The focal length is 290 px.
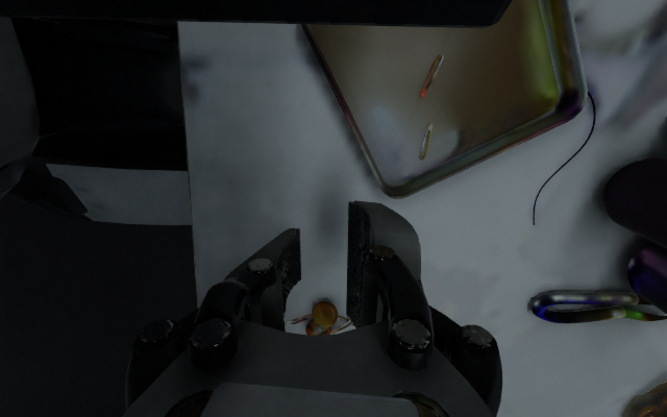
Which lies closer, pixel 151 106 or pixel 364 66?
pixel 364 66

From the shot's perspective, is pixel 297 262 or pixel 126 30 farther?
pixel 126 30

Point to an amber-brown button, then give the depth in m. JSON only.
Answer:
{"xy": [324, 315], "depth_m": 0.212}

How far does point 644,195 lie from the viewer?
15.7 cm

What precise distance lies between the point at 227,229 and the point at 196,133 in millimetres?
64

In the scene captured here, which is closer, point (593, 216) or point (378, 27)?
point (378, 27)

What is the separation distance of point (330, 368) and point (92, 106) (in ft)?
2.17

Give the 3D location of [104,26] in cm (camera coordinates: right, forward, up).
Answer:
(-50.0, 63.8, 39.7)

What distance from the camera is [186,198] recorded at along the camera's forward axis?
612mm

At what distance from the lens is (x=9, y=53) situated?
0.18m

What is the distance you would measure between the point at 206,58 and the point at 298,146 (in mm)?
67

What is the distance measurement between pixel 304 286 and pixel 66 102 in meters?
0.56

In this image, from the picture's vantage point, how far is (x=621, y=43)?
6.13 inches

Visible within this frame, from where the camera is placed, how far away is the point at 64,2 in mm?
19

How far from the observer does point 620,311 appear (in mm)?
211

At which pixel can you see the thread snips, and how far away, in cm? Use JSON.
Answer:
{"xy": [549, 298], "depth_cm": 20.8}

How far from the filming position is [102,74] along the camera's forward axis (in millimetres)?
523

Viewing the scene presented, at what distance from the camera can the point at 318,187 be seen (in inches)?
7.31

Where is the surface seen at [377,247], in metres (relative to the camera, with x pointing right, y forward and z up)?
(0.014, 0.094, -0.013)
